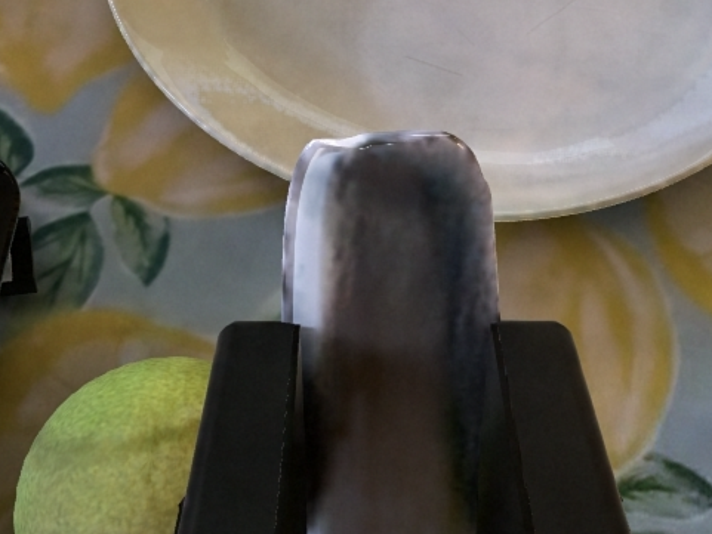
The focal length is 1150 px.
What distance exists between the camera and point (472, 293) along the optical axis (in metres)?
0.092

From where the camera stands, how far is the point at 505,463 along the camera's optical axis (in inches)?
3.14

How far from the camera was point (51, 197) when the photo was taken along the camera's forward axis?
1.074ft

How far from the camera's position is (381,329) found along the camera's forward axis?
93 mm

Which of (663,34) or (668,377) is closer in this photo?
(668,377)

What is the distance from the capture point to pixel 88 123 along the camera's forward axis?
340 millimetres

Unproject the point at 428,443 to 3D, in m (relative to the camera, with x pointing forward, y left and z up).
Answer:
(0.098, -0.006, -0.015)

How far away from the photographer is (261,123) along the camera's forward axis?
313 mm

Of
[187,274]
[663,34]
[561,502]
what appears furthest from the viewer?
[663,34]

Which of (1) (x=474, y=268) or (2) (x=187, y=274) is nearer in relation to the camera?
(1) (x=474, y=268)

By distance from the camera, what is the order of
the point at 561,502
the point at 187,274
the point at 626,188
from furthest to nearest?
1. the point at 187,274
2. the point at 626,188
3. the point at 561,502

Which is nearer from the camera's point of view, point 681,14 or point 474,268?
point 474,268

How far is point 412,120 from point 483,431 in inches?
9.34

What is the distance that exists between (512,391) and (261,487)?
21 mm

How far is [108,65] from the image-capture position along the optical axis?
13.81 inches

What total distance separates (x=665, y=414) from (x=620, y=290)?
0.122ft

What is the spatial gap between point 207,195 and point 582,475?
0.260m

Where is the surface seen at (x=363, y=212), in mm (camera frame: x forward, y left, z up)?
(87, -1, 4)

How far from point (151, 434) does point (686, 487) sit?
13.9 centimetres

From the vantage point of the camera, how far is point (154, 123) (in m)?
0.340

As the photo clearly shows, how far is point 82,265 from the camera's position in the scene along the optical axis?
316 millimetres

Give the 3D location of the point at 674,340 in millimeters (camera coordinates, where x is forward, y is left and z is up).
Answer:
(306, -85, -20)
